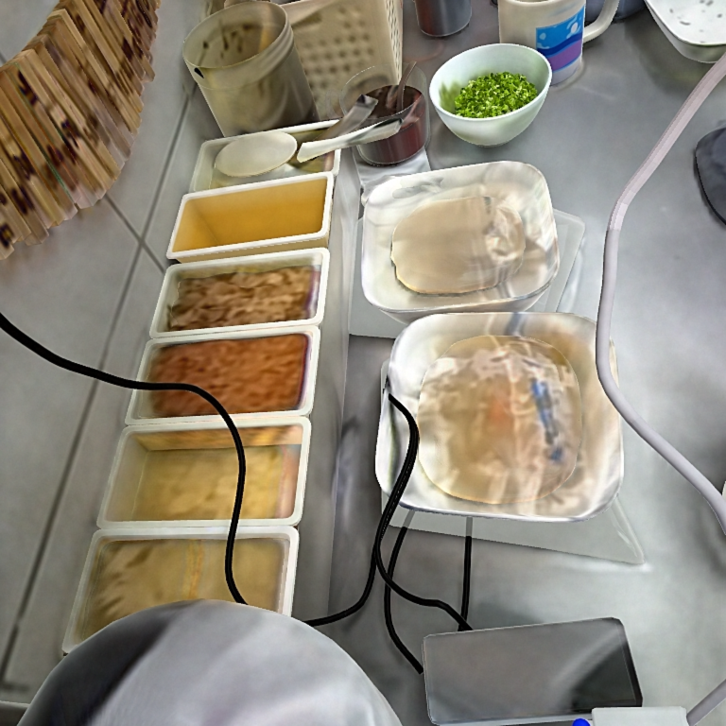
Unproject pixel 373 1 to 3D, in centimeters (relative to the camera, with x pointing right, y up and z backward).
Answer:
(1.0, 33.1, -57.3)

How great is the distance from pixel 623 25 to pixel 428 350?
46.2 cm

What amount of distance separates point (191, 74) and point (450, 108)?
246mm

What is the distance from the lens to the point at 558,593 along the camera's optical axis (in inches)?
15.25

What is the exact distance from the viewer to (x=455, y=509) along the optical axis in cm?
38.2

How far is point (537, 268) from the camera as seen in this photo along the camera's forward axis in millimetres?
464

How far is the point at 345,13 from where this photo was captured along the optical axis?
583mm

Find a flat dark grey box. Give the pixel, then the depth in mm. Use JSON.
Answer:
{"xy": [555, 659], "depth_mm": 316}

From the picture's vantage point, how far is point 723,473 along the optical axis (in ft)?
1.320

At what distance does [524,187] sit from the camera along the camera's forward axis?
0.508 metres

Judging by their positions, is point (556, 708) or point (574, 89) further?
point (574, 89)

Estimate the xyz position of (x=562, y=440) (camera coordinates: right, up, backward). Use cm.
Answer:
(12.4, -4.8, -38.8)

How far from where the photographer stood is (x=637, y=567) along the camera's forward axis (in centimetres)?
38.5

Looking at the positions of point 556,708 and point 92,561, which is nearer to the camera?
point 556,708

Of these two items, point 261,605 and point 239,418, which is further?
point 239,418

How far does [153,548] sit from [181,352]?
14.2 centimetres

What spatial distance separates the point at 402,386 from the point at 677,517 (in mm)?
195

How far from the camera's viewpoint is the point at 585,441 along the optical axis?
1.290ft
